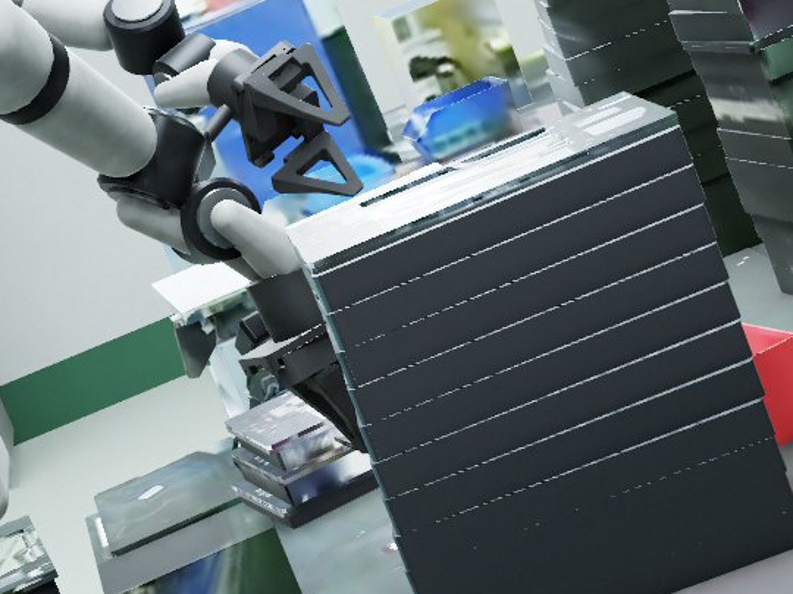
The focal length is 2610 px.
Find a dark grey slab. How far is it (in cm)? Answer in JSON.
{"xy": [451, 376], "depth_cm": 162.3}
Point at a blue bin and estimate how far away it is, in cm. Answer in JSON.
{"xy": [450, 116], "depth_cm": 333.6}
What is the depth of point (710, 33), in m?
2.099
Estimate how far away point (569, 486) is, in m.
1.632
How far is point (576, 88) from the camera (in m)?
2.368
